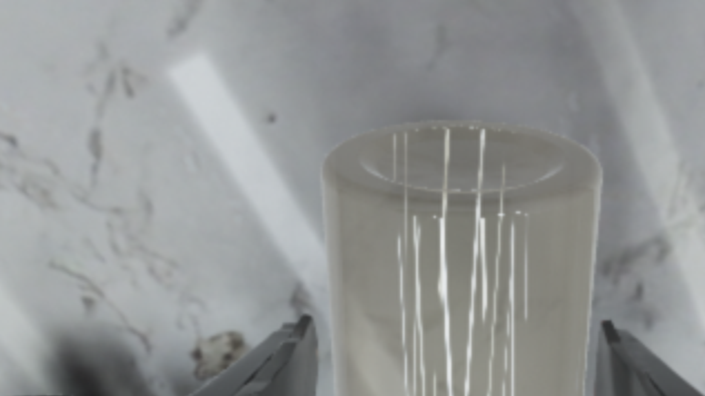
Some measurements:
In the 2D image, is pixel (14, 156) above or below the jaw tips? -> above
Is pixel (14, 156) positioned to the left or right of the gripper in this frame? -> left
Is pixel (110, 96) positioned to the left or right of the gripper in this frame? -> left
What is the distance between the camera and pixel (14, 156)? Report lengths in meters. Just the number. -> 0.15
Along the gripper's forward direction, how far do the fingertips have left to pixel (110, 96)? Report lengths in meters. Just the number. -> 0.03
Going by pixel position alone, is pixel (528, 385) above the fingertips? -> no
